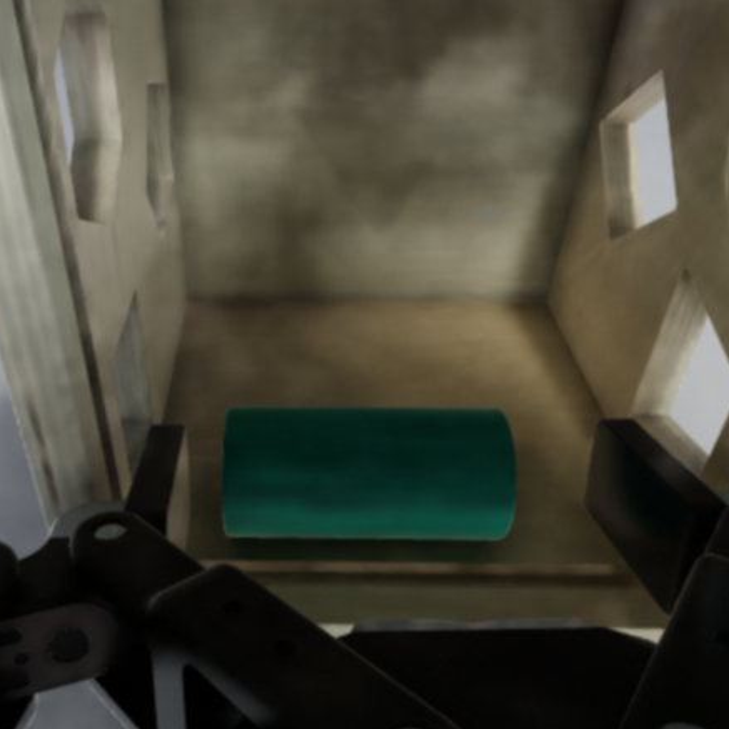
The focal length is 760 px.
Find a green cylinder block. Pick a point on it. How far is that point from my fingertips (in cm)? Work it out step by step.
Where the fingertips would meet: pixel (381, 436), depth ≈ 17.0 cm
Green cylinder block: pixel (326, 484), depth ≈ 15.5 cm
Ahead = object depth - fingertip depth = 15.5 - 17.0 = -1.5 cm
Right of the fingertips ≈ -1.3 cm
Down from the fingertips ≈ 0.9 cm
Straight-line distance = √(ahead² + right² + down²) = √((-1.5)² + (-1.3)² + 0.9²) = 2.2 cm
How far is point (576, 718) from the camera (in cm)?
8.2
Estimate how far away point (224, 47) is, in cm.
20.6
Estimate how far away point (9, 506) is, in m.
0.20
